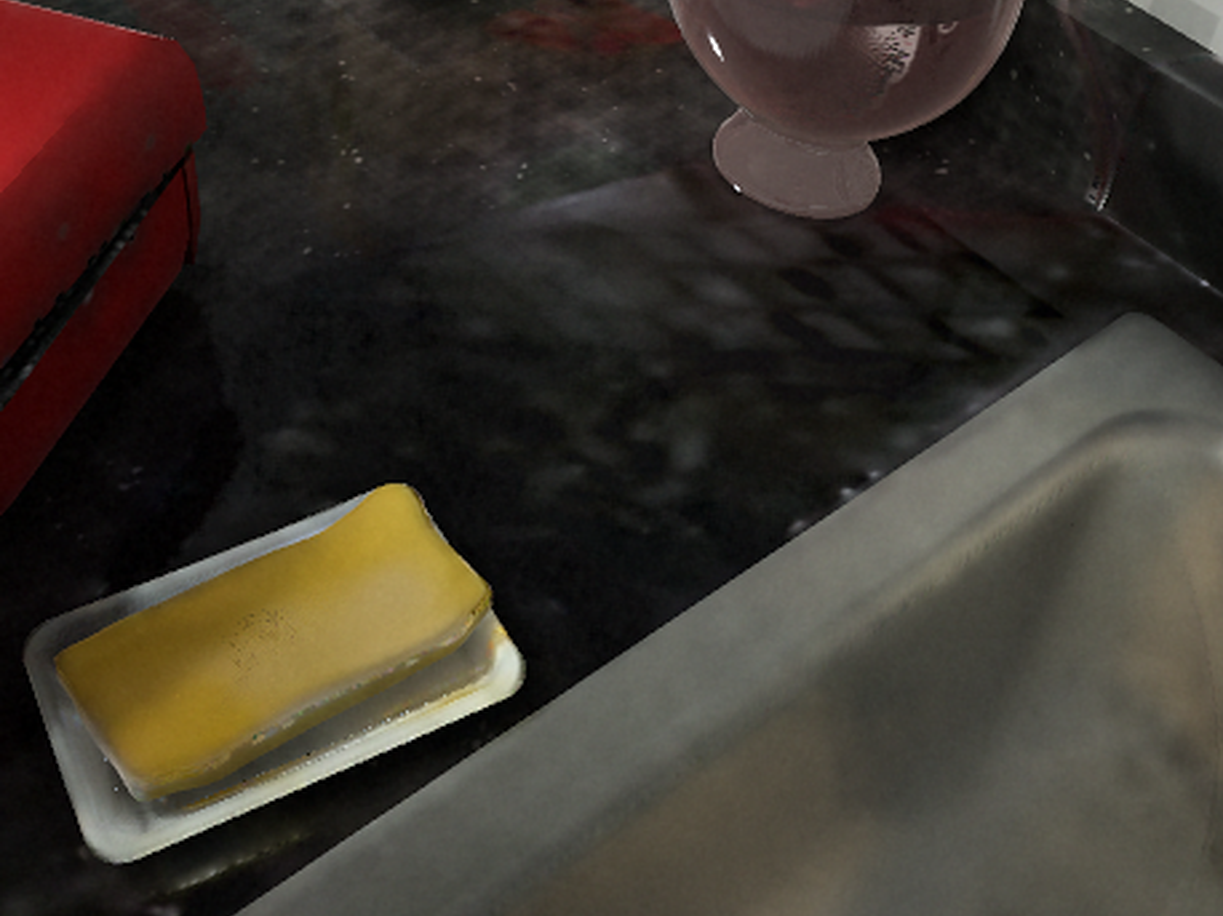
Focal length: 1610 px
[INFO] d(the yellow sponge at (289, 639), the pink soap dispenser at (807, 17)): 222 millimeters
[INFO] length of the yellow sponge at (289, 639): 88 millimeters
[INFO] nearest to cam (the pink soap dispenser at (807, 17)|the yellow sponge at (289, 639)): the yellow sponge
